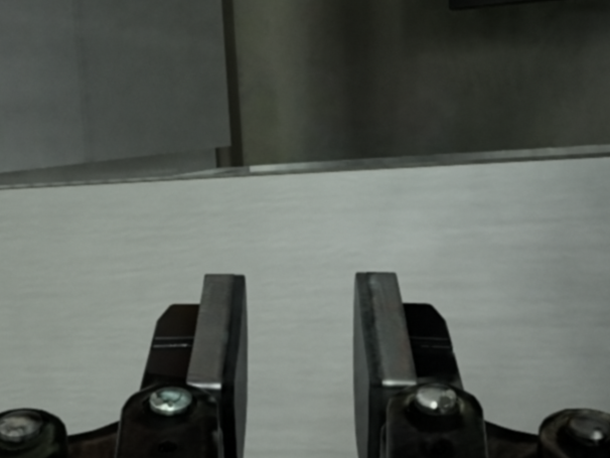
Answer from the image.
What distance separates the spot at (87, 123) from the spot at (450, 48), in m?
0.553 m

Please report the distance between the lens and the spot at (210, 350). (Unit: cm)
15.9 cm

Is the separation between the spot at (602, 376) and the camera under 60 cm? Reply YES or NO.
YES

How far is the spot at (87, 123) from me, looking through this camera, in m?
0.967 m

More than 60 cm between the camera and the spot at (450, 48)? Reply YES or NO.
YES

